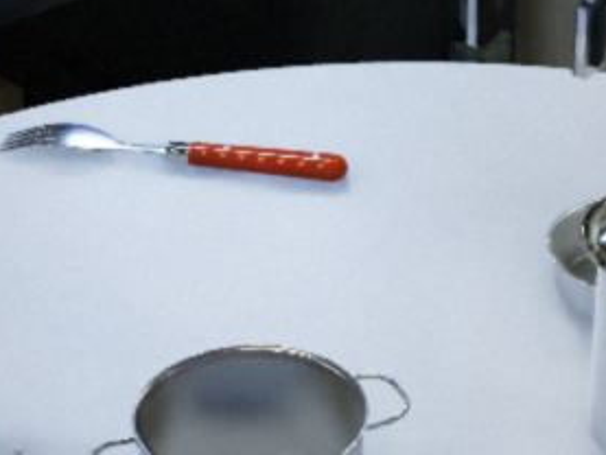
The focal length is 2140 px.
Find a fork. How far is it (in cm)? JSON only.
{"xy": [261, 160], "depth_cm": 116.0}
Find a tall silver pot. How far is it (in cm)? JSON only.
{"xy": [230, 416], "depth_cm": 91.2}
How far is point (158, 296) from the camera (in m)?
1.055
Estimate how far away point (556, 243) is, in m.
1.078
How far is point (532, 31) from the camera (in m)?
2.634
